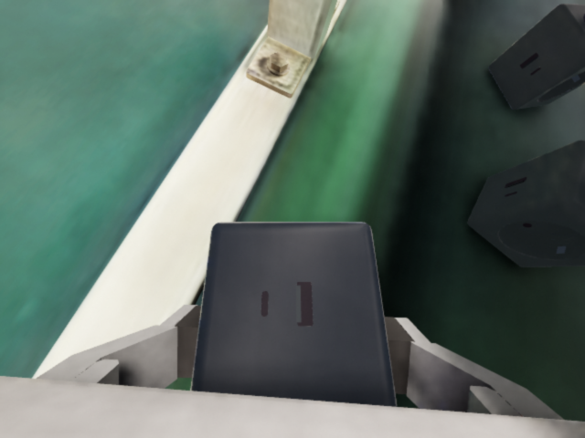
<question>Is point (x=207, y=184) in front of the black cube @ (x=558, y=39), as seen from the camera?</question>
<answer>yes</answer>
<question>In terms of depth, which comes first from the camera: point (x=445, y=60) or the cream upright post @ (x=295, y=33)?</question>
<answer>the cream upright post @ (x=295, y=33)</answer>
<question>Is point (x=540, y=287) nearer to the camera than point (x=122, y=133), or the other way round?</question>
<answer>point (x=122, y=133)</answer>
<question>Distance between the black cube @ (x=558, y=39) and the cream upright post @ (x=295, y=33) please</question>
<answer>222 mm</answer>
<question>If I'm looking through this camera, how far away is point (x=524, y=163)?</question>
<answer>156 mm</answer>
<question>Could you tell me how far apart point (x=111, y=48) and point (x=540, y=287) really are?</question>
<answer>374 mm</answer>
<question>how far away is point (x=111, y=48) from the camera in this shot</question>
<answer>151 mm</answer>
<question>How far is point (x=263, y=57) from where the picture was taken?</question>
<answer>161 mm</answer>
